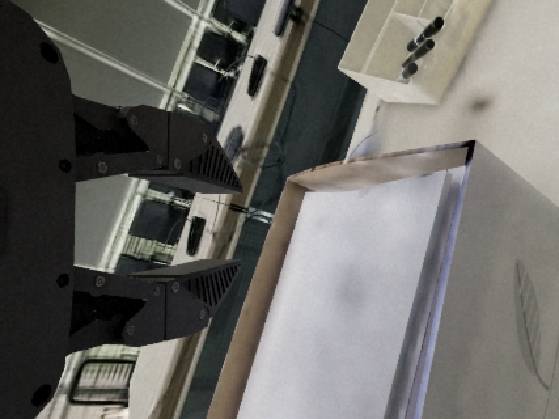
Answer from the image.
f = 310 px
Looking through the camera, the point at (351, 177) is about 268 millimetres away.
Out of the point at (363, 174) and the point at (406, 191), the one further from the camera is the point at (363, 174).
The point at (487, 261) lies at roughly 137 millimetres from the camera.
